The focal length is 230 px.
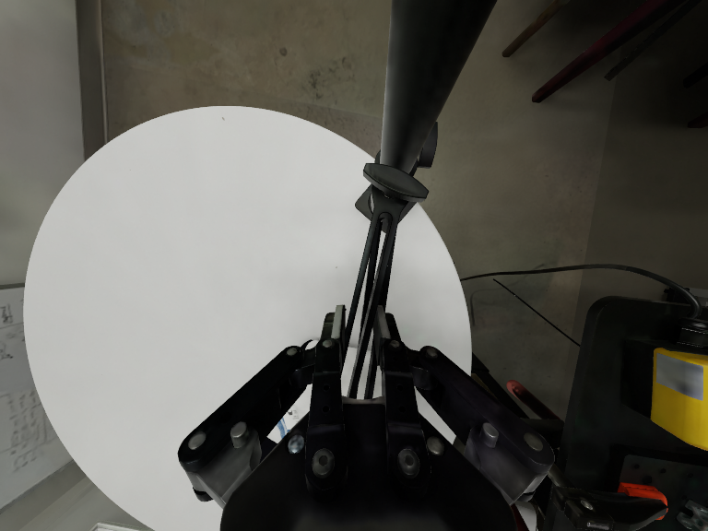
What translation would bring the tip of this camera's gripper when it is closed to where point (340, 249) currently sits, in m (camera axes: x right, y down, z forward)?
(-0.027, -0.065, 0.227)

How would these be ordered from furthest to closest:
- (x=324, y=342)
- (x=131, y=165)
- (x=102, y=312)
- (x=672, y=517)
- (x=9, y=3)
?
(x=9, y=3), (x=102, y=312), (x=131, y=165), (x=672, y=517), (x=324, y=342)

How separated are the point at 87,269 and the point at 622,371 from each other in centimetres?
84.4

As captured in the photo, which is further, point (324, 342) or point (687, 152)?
point (687, 152)

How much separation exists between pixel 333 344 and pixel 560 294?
1316mm

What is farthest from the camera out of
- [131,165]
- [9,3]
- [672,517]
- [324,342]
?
[9,3]

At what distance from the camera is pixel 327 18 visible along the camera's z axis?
101.3 centimetres

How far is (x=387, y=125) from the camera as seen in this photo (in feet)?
0.380

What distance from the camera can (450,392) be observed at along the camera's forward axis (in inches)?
3.97

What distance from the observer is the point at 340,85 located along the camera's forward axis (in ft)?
3.397

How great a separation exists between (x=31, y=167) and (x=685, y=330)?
1.845m

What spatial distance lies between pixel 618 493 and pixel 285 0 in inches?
68.16

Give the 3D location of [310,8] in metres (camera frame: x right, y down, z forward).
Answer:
(-0.196, -1.150, 1.016)

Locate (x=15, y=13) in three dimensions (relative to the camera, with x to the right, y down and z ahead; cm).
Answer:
(-128.7, -95.8, 86.2)

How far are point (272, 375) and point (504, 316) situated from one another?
1.230m

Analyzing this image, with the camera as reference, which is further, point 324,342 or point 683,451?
point 683,451

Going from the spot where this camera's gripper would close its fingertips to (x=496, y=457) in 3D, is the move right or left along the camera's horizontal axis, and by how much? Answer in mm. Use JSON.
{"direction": "right", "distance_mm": 46}

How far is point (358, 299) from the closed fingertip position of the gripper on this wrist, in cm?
2.3

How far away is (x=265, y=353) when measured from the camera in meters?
0.427

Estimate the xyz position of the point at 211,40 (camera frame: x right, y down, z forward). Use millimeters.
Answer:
(-673, -1065, 1072)

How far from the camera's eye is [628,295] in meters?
1.003

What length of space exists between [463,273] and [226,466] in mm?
1133

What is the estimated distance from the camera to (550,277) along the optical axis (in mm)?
1028

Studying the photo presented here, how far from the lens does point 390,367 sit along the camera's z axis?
109 millimetres

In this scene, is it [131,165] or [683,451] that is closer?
[683,451]

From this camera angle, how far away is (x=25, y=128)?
907 millimetres

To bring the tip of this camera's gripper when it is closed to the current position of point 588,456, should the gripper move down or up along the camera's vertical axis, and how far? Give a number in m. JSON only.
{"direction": "down", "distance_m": 0.177}
